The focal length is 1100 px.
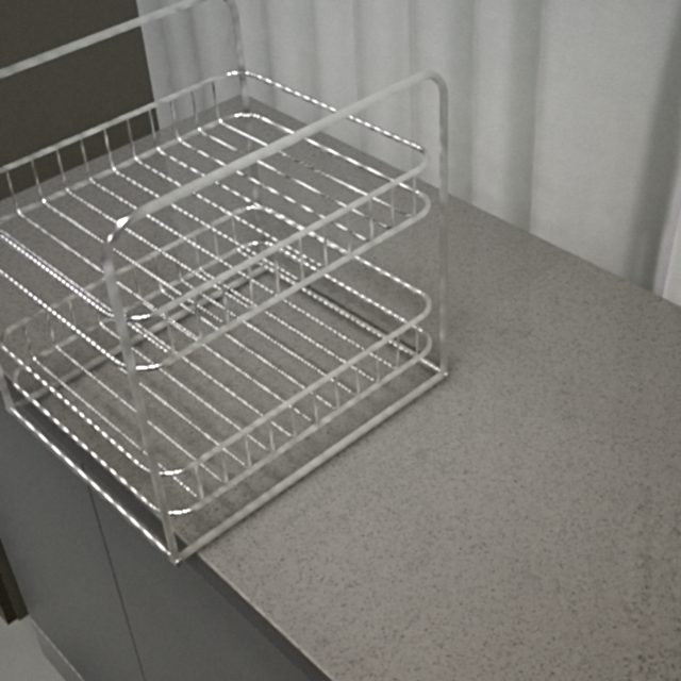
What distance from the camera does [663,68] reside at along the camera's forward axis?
120.9 cm

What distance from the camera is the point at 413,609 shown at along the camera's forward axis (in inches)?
37.37

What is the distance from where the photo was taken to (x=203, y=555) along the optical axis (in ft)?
3.314

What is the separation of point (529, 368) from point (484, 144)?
0.352 m

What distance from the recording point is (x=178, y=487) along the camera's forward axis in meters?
1.080

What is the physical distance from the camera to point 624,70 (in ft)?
4.002

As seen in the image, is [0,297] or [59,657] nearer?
[0,297]

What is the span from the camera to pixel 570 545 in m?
0.994

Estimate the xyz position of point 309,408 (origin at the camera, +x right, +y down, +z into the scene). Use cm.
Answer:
(-3.3, 7.2, 116.1)

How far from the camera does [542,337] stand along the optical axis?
122.9 centimetres

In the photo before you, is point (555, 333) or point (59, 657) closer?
point (555, 333)

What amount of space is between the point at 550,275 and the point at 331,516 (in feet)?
1.502

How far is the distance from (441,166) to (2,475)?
0.848 metres

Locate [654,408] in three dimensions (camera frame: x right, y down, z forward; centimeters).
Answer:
(32.4, 7.0, 112.9)

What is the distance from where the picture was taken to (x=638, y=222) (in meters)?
1.337

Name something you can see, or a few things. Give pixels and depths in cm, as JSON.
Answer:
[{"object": "wire rack", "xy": [298, 135], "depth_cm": 87.3}]

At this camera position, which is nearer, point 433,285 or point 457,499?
point 457,499

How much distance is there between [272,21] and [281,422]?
2.416ft
